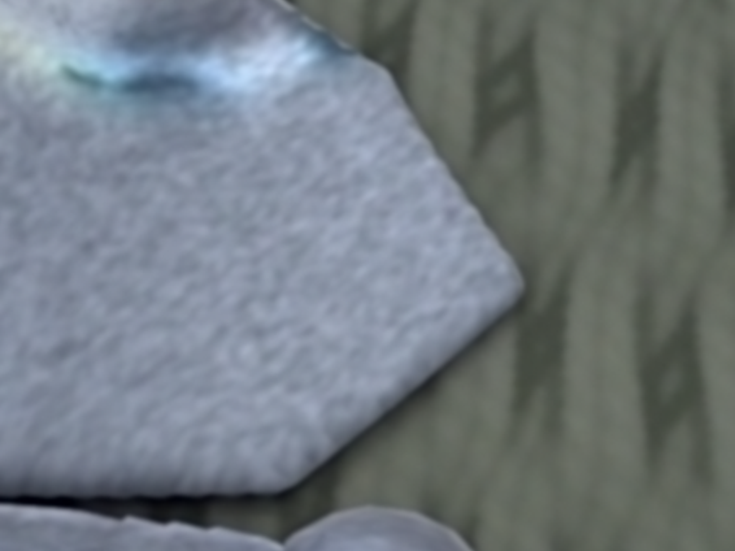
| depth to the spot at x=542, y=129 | 134 mm |
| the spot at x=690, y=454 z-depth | 117 mm |
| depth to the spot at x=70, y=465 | 108 mm |
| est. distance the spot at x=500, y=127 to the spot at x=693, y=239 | 19 mm |
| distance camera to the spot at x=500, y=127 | 134 mm |
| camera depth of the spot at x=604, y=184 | 131 mm |
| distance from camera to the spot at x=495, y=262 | 121 mm |
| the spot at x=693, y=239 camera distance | 128 mm |
